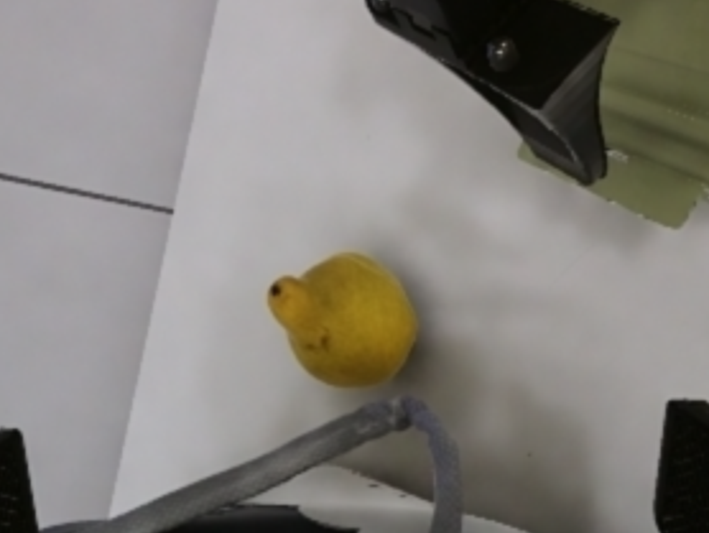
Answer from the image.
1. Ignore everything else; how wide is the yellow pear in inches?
2.7 inches
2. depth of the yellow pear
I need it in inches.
14.5 inches
